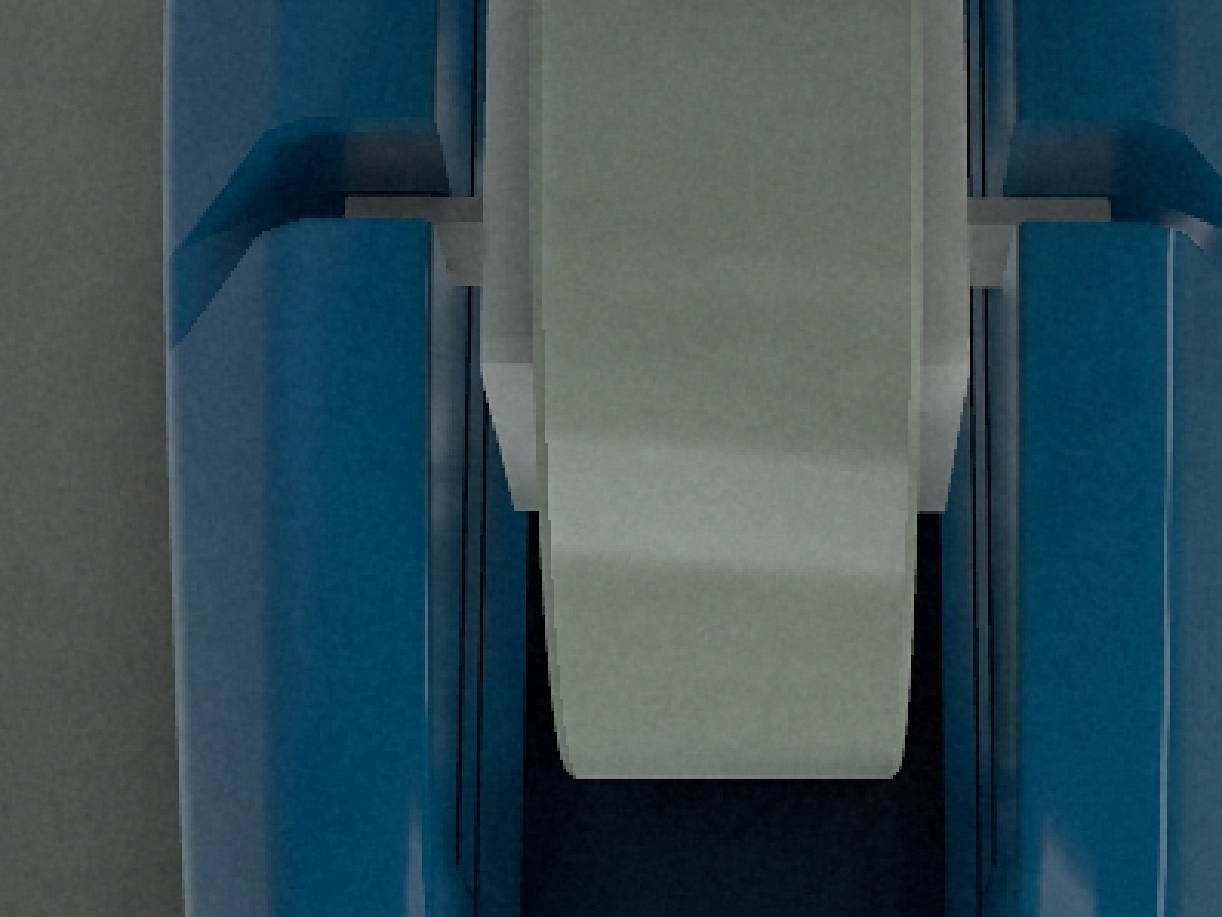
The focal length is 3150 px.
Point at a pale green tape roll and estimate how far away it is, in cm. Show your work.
Pixel: (749, 186)
Edges: (533, 360), (920, 360)
Size in pixels = 920 - 533 = 387 px
Actual size: about 1.4 cm
Depth = focal length * actual size / size in pixels = 3150 * 1.4 / 387 = 11.4 cm
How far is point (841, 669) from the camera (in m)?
0.12
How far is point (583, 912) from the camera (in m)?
0.16
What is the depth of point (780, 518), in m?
0.12
